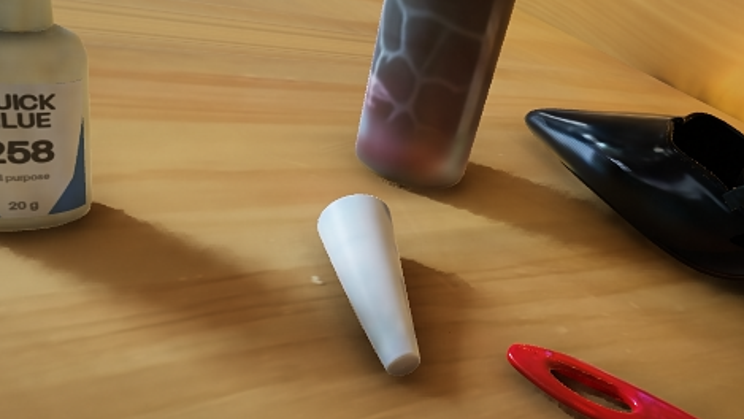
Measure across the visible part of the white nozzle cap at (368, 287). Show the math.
Physical size ~ 1.7 cm
Edges: (347, 296), (402, 274)
Size in pixels = sqrt((402 - 347)**2 + (296 - 274)**2) = 59 px
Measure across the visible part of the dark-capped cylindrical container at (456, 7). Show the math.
Physical size ~ 4.7 cm
Edges: (374, 49), (491, 82)
Size in pixels = sqrt((491 - 374)**2 + (82 - 49)**2) = 122 px
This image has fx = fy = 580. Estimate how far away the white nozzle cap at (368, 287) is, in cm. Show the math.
Distance = focal length * physical size / size in pixels = 580 * 1.7 / 59 = 16.7 cm
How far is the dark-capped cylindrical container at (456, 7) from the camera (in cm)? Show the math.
Distance = focal length * physical size / size in pixels = 580 * 4.7 / 122 = 22.3 cm
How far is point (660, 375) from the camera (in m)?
0.174
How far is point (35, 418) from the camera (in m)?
0.113
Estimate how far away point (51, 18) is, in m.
0.143
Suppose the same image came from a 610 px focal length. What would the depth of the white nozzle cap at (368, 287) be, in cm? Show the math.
Distance = focal length * physical size / size in pixels = 610 * 1.7 / 59 = 17.6 cm
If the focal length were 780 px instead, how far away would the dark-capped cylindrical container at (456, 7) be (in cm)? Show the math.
Distance = focal length * physical size / size in pixels = 780 * 4.7 / 122 = 30.0 cm
